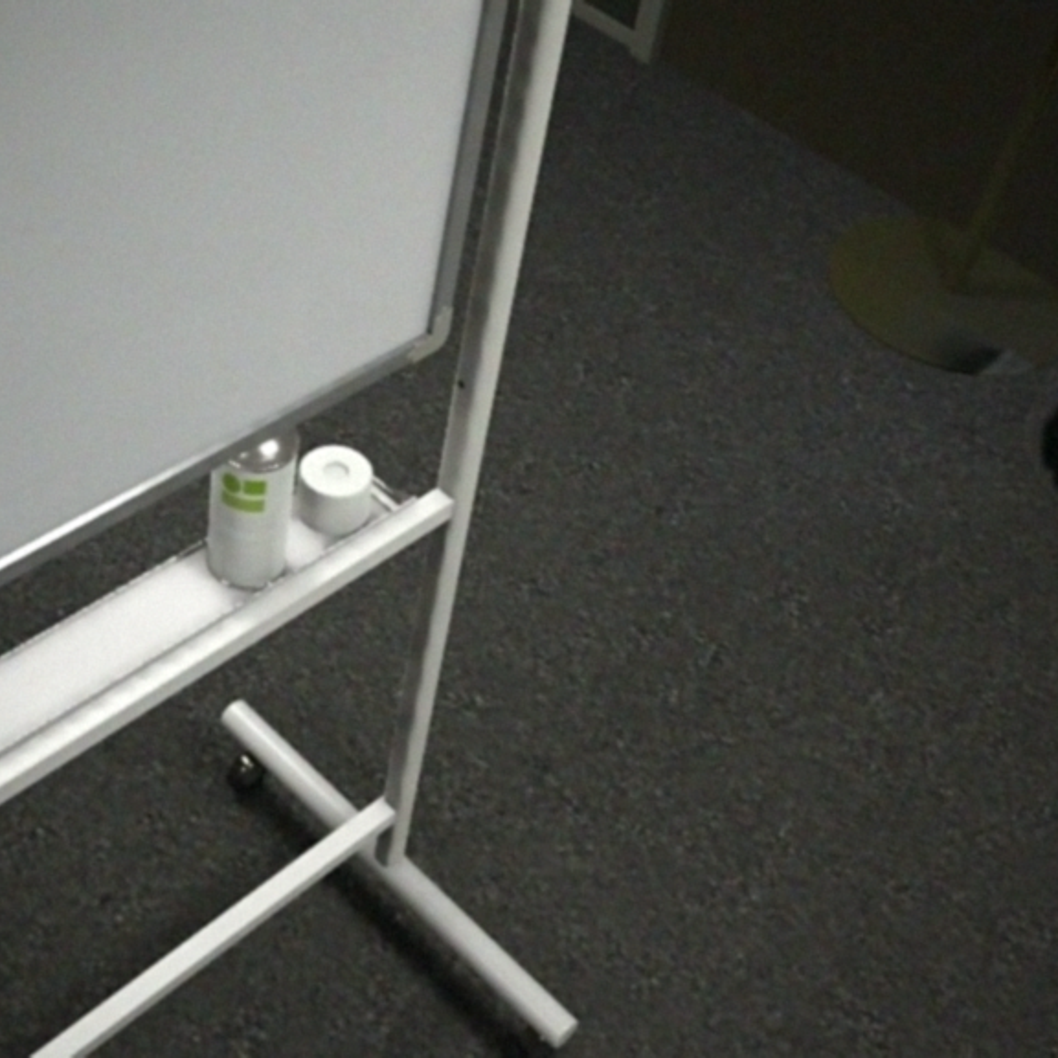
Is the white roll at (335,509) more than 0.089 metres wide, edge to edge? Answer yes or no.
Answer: no
